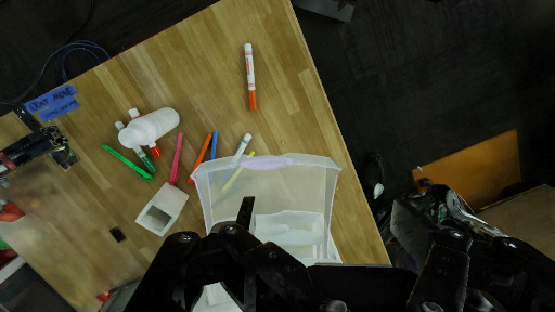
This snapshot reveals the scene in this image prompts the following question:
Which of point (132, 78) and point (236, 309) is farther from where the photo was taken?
point (132, 78)

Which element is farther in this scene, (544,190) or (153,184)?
(544,190)

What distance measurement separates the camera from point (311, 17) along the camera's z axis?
46.88 inches

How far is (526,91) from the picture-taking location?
137.0 cm

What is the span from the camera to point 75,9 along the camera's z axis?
1125mm

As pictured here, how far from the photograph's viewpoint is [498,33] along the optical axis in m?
1.261

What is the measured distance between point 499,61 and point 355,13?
0.829 meters

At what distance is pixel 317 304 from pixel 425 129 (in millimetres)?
1591

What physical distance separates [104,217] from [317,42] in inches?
44.61

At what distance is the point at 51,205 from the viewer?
618mm

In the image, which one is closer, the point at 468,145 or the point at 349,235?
the point at 349,235

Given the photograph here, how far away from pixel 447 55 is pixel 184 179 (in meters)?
1.422

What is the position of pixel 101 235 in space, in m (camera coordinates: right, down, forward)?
(-0.467, 0.211, 0.654)

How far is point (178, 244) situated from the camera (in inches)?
3.88

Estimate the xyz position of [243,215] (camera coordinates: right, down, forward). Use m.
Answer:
(-0.018, 0.031, 0.129)

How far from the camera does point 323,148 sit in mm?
610

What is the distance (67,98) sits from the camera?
0.538 meters
